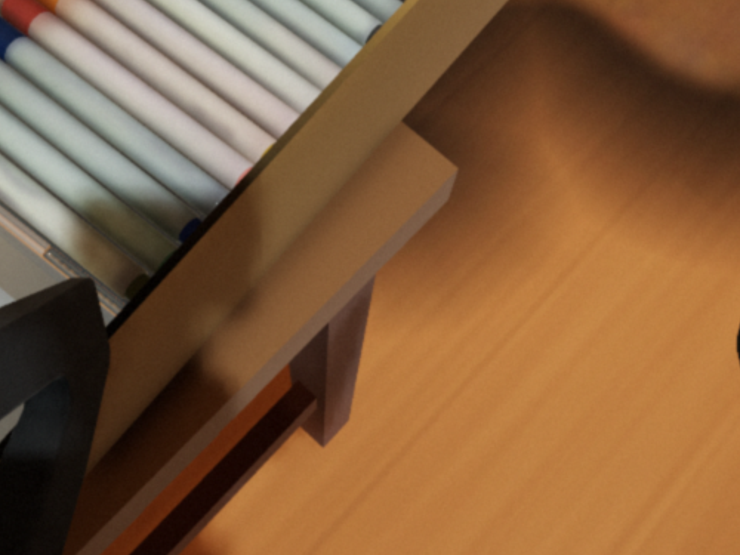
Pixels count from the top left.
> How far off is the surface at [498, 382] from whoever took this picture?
739 mm.
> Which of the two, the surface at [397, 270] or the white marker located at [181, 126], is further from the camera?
The surface at [397, 270].
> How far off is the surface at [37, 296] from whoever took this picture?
110 mm.
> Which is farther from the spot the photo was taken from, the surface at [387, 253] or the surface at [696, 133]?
The surface at [696, 133].
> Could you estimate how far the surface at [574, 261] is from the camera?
780 mm.
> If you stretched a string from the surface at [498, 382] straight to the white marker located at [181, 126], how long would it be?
513 mm.
